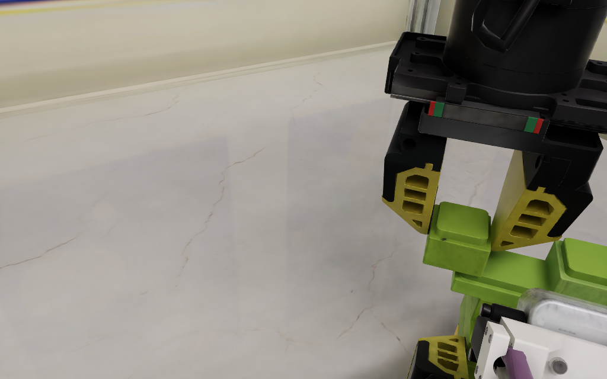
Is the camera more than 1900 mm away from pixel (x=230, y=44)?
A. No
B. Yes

A

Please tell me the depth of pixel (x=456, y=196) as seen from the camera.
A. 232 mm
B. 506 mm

B

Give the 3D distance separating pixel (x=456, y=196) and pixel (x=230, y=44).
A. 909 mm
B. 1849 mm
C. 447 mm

C

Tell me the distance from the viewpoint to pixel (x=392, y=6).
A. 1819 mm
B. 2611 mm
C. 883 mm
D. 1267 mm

C

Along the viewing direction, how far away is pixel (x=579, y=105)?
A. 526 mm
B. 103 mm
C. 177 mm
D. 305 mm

C

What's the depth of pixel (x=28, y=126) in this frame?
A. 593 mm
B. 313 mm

A

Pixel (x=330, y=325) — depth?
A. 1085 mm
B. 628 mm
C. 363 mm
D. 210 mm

C

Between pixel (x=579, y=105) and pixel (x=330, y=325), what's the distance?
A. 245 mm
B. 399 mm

A

